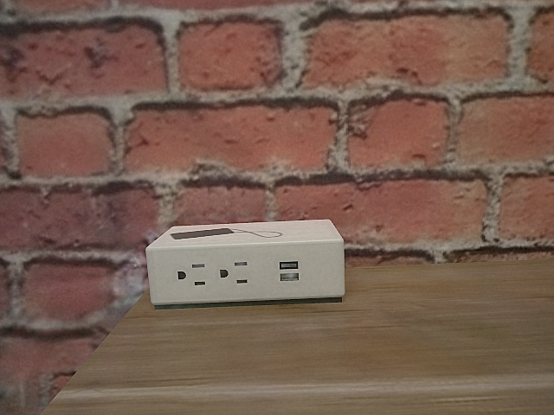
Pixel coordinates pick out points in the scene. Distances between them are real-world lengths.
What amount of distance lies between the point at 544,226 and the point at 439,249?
97mm

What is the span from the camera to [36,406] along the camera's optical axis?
413 millimetres

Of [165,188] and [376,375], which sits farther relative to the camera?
[165,188]

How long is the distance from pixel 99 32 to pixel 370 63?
237 mm

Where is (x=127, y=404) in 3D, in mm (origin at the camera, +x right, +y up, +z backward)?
(-70, -92, -188)

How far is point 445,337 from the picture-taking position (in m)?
0.234

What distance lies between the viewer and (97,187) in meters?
0.371

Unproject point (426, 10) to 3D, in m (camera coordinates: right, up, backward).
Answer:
(0.127, 0.168, -0.341)

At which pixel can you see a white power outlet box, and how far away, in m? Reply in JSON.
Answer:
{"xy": [209, 250], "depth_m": 0.280}

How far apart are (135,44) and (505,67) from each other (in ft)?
1.054

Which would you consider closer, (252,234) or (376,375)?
(376,375)

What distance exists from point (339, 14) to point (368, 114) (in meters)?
0.088

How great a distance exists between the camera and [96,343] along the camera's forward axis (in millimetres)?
399

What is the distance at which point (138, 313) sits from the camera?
0.933 feet

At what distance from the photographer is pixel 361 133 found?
360mm

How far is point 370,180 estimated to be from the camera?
1.198 feet

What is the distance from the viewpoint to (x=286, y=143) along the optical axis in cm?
36.2

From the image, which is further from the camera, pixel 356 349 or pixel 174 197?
pixel 174 197
